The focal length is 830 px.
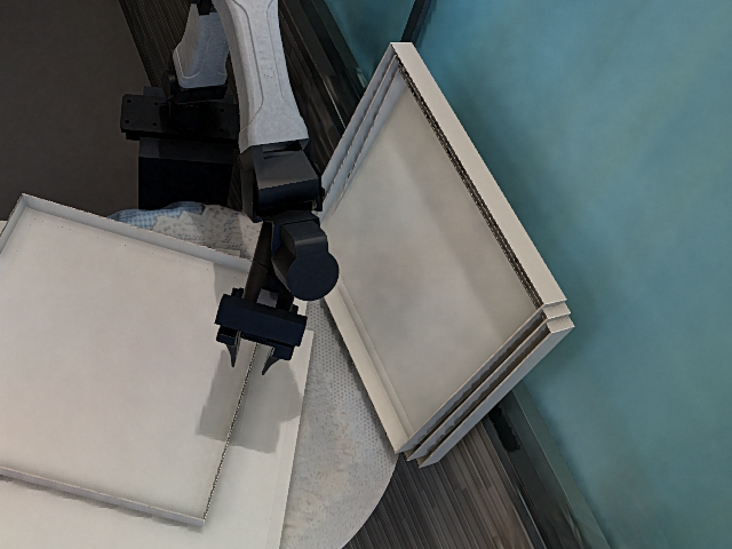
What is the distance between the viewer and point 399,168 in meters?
1.000

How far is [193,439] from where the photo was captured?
102.1 centimetres

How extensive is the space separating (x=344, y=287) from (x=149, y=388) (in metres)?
0.295

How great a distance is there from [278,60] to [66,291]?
446mm

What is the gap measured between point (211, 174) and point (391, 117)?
0.394 metres

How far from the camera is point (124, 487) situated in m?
0.973

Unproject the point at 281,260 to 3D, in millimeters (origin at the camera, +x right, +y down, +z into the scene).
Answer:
(-86, -15, 844)

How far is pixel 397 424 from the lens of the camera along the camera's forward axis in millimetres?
1072

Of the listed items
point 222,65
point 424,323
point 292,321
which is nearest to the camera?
point 292,321

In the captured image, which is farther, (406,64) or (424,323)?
(424,323)

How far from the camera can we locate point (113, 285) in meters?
1.101

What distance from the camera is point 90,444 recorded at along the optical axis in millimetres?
990

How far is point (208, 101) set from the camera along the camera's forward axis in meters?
1.218

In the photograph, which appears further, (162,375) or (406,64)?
(162,375)

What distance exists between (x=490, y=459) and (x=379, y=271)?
0.896 ft

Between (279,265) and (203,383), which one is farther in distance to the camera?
(203,383)

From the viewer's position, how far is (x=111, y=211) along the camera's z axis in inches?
81.53

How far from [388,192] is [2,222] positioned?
525mm

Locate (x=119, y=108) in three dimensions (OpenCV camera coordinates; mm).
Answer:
(-667, -450, 2237)

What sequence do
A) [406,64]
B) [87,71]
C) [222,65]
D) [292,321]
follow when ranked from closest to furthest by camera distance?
[292,321] → [406,64] → [222,65] → [87,71]

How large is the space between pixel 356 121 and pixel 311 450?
0.420m

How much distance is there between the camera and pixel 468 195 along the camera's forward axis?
899 millimetres

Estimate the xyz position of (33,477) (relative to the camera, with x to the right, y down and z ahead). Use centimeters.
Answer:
(-37.5, 22.9, 93.3)
